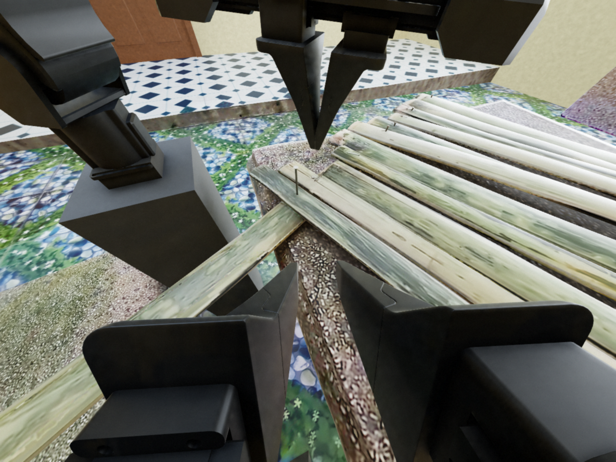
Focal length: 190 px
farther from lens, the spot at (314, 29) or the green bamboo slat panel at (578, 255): green bamboo slat panel at (578, 255)
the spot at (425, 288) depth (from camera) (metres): 0.135
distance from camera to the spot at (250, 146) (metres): 1.396
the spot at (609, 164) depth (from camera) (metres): 0.231
